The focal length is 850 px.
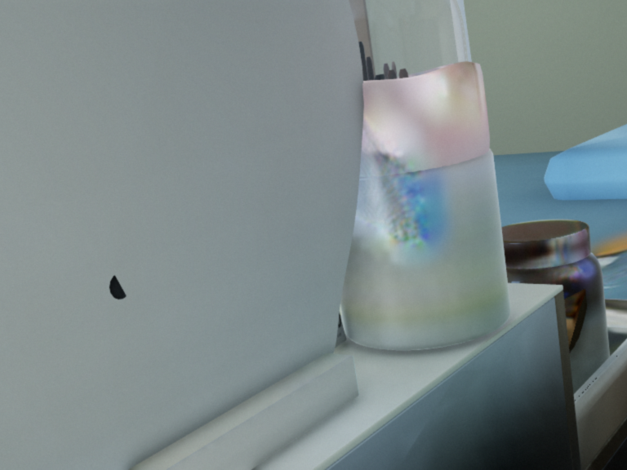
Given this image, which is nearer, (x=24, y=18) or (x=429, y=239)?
(x=24, y=18)

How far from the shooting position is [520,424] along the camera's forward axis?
55.5 centimetres

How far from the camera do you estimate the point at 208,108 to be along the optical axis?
39.4cm

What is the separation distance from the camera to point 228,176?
40.5 cm

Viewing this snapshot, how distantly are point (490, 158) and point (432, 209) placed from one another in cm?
5.6

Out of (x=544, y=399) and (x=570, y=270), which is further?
(x=570, y=270)

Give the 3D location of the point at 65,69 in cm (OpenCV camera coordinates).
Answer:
(-9.7, -6.5, 33.3)

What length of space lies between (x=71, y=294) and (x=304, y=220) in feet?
0.491

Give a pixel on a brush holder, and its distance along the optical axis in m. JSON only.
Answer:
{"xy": [436, 248], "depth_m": 0.503}

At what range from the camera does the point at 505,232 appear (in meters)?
0.772

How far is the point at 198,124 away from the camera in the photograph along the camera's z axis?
1.278 feet

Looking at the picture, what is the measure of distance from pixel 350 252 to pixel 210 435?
179 millimetres

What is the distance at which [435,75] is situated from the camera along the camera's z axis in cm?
48.9

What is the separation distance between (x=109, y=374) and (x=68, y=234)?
0.062m

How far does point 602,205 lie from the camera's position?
70.49 inches

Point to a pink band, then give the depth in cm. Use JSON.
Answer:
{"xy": [408, 112], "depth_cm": 48.9}

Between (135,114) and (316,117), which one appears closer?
(135,114)

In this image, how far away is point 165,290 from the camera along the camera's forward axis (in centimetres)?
37.5

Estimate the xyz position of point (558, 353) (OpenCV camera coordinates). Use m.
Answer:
(0.175, 0.085, 0.604)
